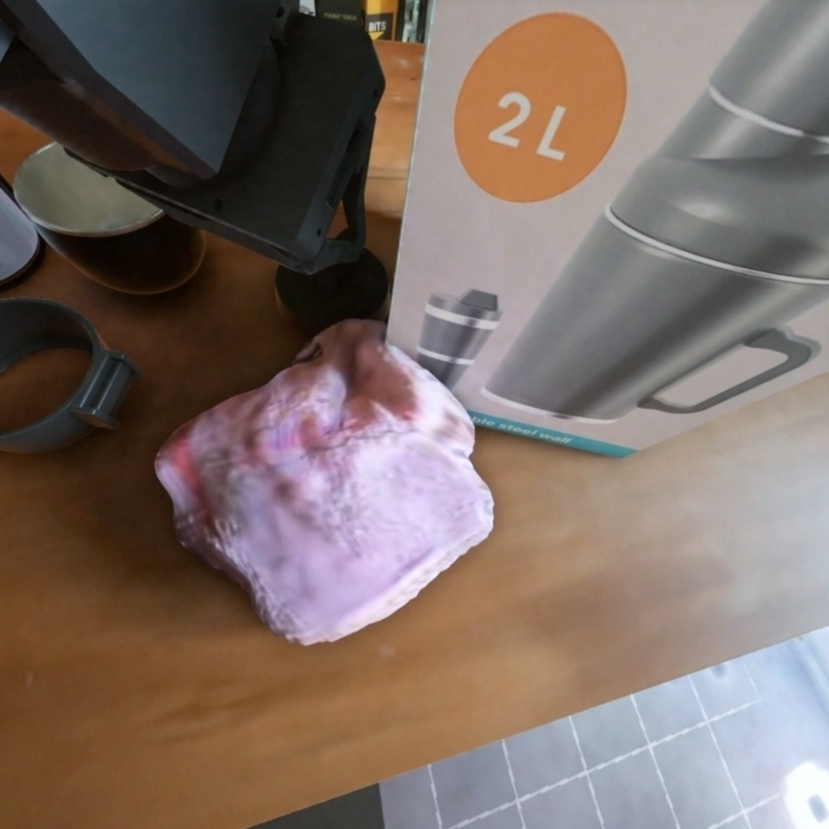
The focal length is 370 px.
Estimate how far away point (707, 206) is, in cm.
9.0
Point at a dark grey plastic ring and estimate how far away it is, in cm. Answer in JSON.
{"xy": [114, 371], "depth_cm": 18.1}
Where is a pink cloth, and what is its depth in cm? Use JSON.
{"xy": [340, 544], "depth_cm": 14.6}
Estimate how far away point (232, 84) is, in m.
0.09
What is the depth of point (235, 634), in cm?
16.9
